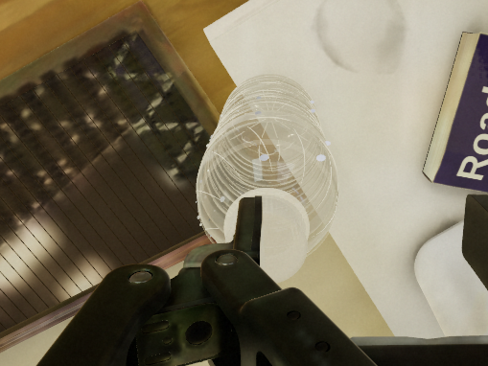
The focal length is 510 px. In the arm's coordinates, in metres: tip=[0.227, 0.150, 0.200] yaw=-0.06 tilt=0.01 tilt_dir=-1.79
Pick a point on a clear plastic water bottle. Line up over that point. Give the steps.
Clear plastic water bottle: at (268, 154)
Where the gripper would land: (314, 95)
Gap right in the picture: about -0.031 m
Gap up in the picture: about 0.010 m, after correcting for the viewing angle (in raw pixels, the point is below the landing spot)
Picture right, in the arm's axes = (cos(yaw), sin(yaw)) = (cos(-0.06), sin(-0.06)) = (0.998, -0.060)
Picture up, in the arm's axes = (-sin(yaw), cos(yaw)) = (0.060, 0.998)
Move = gap right * picture right + gap up * picture up = -0.031 * (0.998, -0.060) + 0.010 * (0.060, 0.998) = (-0.030, 0.012) m
Goal = tip + move = (0.227, 0.150) + (-0.030, 0.012) = (0.197, 0.162) m
Distance to move = sqrt((-0.030)^2 + 0.012^2) = 0.032 m
Lined up to begin with (within 0.02 m)? 0.032 >= 0.02, so no
